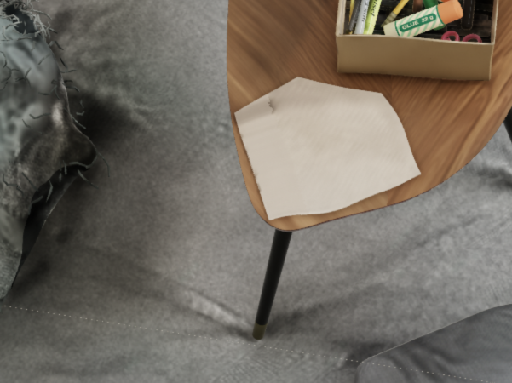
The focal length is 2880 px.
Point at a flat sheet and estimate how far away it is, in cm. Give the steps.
Pixel: (339, 161)
Endpoints: (253, 168), (396, 113)
Apparent size = sqrt((396 - 253)**2 + (168 - 113)**2) = 153 px
Physical size ~ 19.6 cm
Distance = focal length * physical size / apparent size = 2880 * 19.6 / 153 = 368.9 cm
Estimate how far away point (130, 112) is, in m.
4.147
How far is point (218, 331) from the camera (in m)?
4.064
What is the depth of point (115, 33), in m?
4.199
